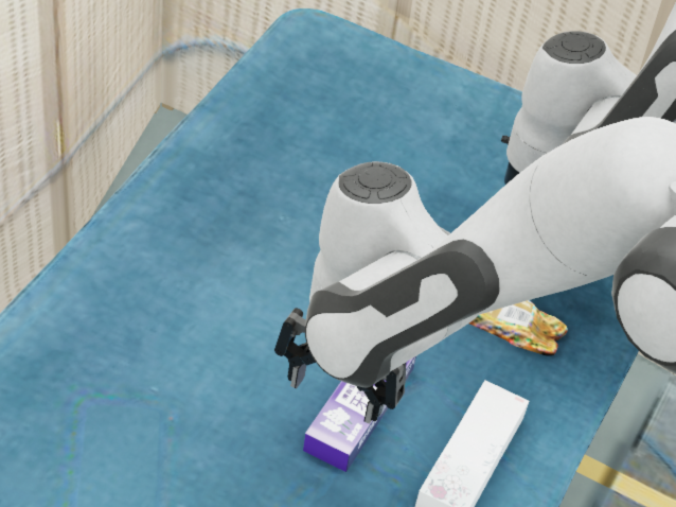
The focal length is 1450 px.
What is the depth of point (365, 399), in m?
1.726
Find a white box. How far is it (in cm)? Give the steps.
Position in the image: (475, 466)
Edge pixels: (449, 442), (495, 467)
Span in pixels = √((495 − 449)² + (467 − 442)²) = 52 px
Real span ≈ 6.1 cm
Depth = focal length × real span ÷ span in pixels = 1450 × 6.1 ÷ 52 = 170.1 cm
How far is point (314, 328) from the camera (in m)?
1.320
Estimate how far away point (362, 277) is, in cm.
132.5
